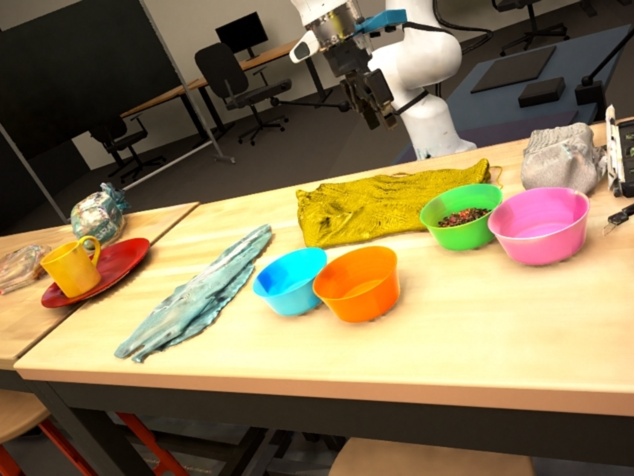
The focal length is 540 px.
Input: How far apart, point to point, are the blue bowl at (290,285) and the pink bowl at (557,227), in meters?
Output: 0.395 metres.
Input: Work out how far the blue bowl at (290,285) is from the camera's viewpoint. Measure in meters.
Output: 0.837 metres.
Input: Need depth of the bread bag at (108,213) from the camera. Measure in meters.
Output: 1.488 metres.
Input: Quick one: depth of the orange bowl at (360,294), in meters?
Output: 0.647 metres.
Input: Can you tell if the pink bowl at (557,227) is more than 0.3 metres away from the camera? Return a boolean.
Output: True
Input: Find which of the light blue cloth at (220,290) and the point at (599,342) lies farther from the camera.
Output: The light blue cloth at (220,290).
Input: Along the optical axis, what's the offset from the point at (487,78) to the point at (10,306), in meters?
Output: -0.703 metres.
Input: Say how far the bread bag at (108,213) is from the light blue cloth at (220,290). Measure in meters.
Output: 0.709 metres.
